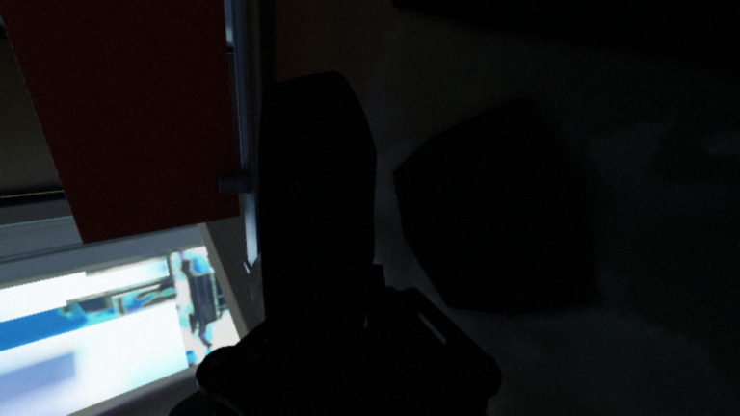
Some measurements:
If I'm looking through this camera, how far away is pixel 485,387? 3.6 inches
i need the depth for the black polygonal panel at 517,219 10.3 inches
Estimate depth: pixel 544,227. 9.6 inches
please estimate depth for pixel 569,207 9.1 inches
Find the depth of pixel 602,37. 7.9 inches
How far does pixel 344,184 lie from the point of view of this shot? 5.4 inches
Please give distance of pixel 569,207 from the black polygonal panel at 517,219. 1.6 inches
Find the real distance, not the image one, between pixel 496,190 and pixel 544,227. 1.9 inches
